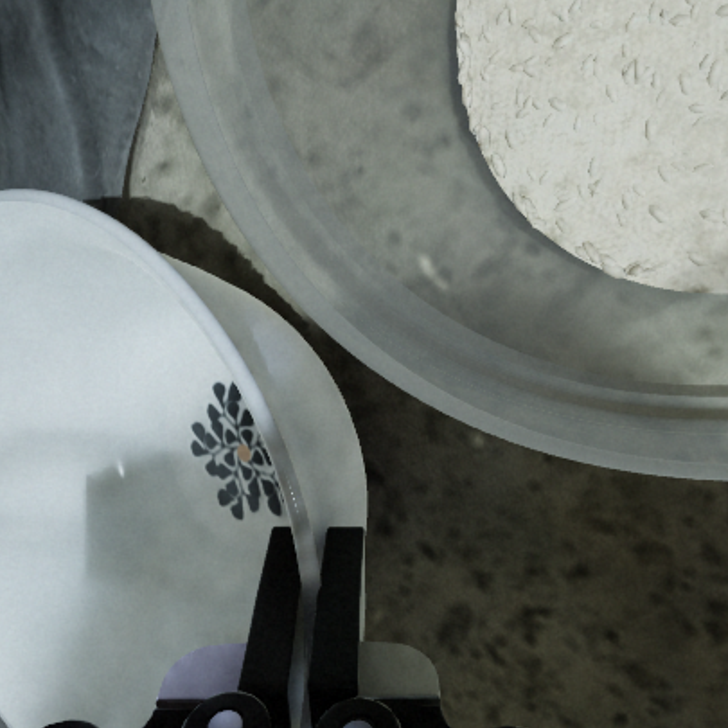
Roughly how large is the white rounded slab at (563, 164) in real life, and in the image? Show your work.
Actual span ~ 2.2 cm
Edges: (529, 111), (587, 202)
Span in pixels = sqrt((587 - 529)**2 + (202 - 111)**2) = 108 px
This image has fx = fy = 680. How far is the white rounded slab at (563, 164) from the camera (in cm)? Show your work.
Distance = focal length * actual span / span in pixels = 680 * 2.2 / 108 = 13.9 cm
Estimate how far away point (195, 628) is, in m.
0.204
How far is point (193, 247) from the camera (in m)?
0.208
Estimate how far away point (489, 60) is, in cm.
13.9
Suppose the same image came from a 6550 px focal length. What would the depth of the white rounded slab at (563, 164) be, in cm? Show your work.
Distance = focal length * actual span / span in pixels = 6550 * 2.2 / 108 = 133.4 cm
